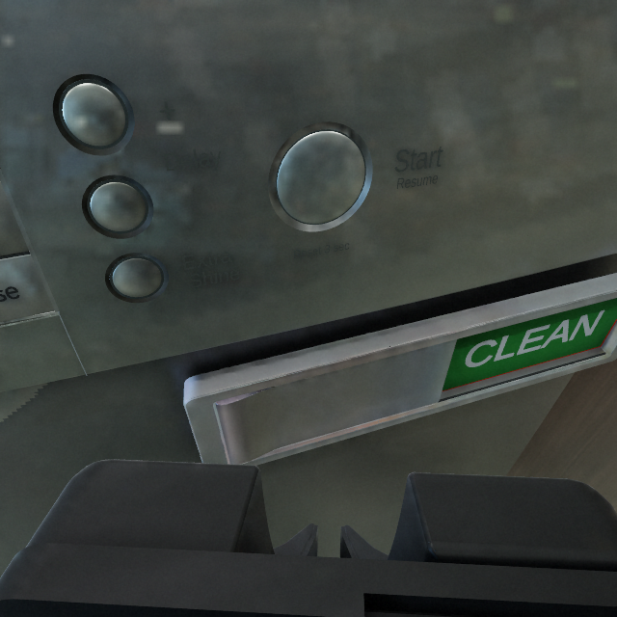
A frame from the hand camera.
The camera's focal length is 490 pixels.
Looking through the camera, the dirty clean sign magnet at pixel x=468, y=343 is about 18 centimetres away.
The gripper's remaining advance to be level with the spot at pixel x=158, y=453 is 2 centimetres.
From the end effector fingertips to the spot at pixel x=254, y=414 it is 4 centimetres.
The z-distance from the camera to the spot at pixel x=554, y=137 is 12 centimetres.
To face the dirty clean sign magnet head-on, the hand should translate 5 centimetres right and 4 centimetres up.
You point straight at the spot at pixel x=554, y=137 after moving 5 centimetres right and 12 centimetres up.
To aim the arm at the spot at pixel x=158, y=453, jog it 6 centimetres left and 1 centimetre up.
